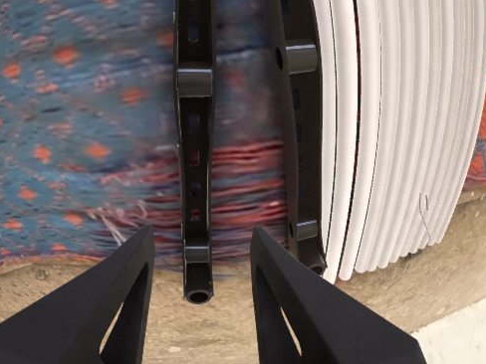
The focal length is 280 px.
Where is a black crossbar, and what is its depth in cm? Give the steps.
Position in the image: (190, 57)
Edges: (173, 88), (215, 88)
Size in pixels = 215 − 173 = 42 px
Actual size ≈ 2.0 cm
Depth = focal length × actual size / size in pixels = 280 × 2.0 / 42 = 13.3 cm
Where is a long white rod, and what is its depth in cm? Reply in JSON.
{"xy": [346, 57], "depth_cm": 12.9}
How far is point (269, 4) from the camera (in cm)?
11.8
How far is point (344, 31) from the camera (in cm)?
12.0
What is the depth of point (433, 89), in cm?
13.8
